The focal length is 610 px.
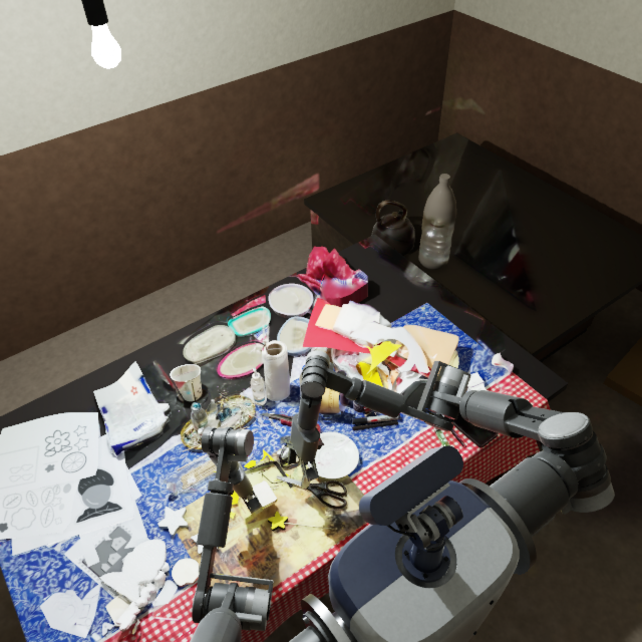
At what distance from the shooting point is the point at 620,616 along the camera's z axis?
6.992 ft

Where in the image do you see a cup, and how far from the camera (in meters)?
(183, 384), 1.825 meters

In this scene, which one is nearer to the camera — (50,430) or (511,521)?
(511,521)

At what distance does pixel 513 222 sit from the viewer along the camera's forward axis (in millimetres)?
2681

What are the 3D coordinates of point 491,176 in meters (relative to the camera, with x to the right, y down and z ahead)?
(0.818, -0.697, 2.937)

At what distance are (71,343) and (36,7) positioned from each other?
1546mm

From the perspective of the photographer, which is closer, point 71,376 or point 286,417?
point 286,417

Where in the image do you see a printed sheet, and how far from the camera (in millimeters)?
(33, 525), 1619 millimeters

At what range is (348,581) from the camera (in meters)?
0.885

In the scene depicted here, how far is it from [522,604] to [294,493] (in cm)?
107.6

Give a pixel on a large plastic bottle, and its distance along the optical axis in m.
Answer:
[434, 241], 2.360 m

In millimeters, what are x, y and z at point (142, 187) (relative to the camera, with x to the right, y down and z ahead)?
(-856, -644, 2935)

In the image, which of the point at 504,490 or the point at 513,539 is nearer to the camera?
the point at 513,539

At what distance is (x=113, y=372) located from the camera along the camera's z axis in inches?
78.16

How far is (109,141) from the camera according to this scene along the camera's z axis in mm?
2705

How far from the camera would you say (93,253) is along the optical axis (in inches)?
117.56

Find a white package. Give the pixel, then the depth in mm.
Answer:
[126, 399], 1843 mm

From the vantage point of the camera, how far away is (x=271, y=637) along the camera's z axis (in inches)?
83.15

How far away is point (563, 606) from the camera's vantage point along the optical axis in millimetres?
2159

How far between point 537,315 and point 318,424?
1.002m

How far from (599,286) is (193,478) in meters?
1.697

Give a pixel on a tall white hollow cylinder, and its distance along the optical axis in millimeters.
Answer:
(273, 348), 1797 millimeters
